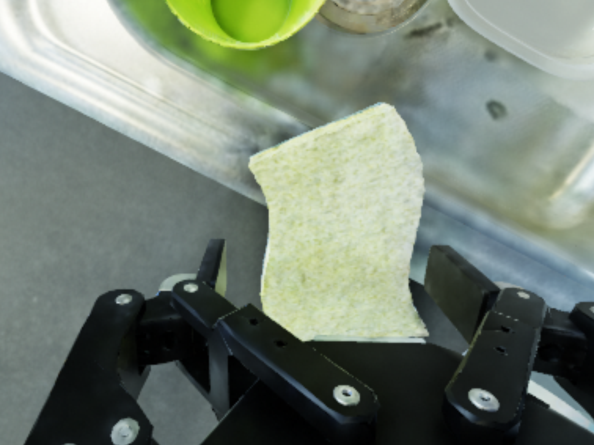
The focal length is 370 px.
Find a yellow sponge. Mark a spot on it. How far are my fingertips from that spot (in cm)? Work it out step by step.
Where the fingertips would meet: pixel (321, 249), depth ≈ 17.2 cm
Yellow sponge: pixel (319, 250), depth ≈ 16.8 cm
Ahead = object depth - fingertip depth = 16.8 - 17.2 = -0.4 cm
Right of the fingertips ≈ -0.1 cm
Down from the fingertips ≈ 0.0 cm
Straight-line distance = sqrt(ahead^2 + right^2 + down^2) = sqrt((-0.4)^2 + (-0.1)^2 + 0.0^2) = 0.4 cm
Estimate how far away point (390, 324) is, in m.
0.18
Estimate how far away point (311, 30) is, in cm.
28.0
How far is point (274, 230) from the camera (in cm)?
16.5
